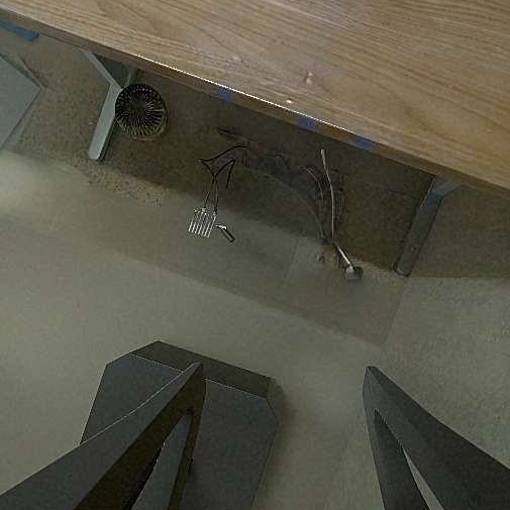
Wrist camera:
**Question:** For alignment with the spot at (400, 34), what lateral step should the arm take? (in centimeters)
**Answer:** Maybe 12.4 cm right.

**Question:** How much should the hand move in the plane at right angles to the fingers to point right at the spot at (426, 108)? (in centimeters)
**Answer:** Shift 15.3 cm right and 10.9 cm up.

**Question:** How far must you still advance to be level with the spot at (426, 48)? (in centimeters)
**Answer:** The spot at (426, 48) is 31.8 cm ahead.

